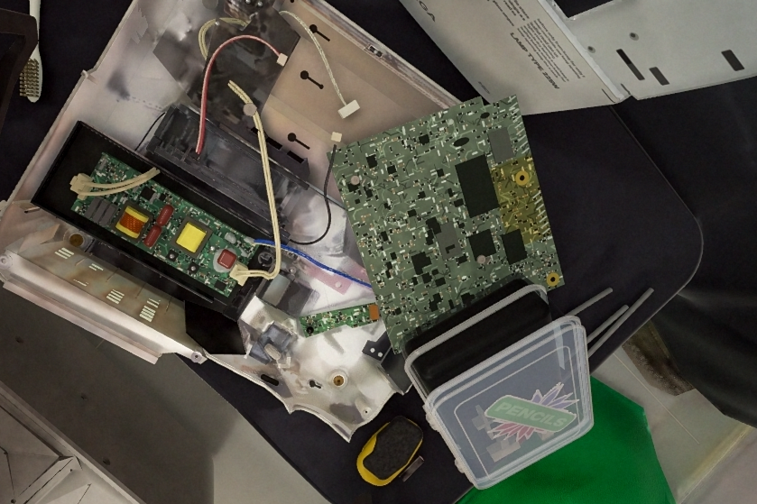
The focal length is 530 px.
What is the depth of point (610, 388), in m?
0.79
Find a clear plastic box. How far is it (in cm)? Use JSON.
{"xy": [489, 343], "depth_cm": 33.0}
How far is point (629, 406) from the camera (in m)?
0.80
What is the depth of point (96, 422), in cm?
49.8
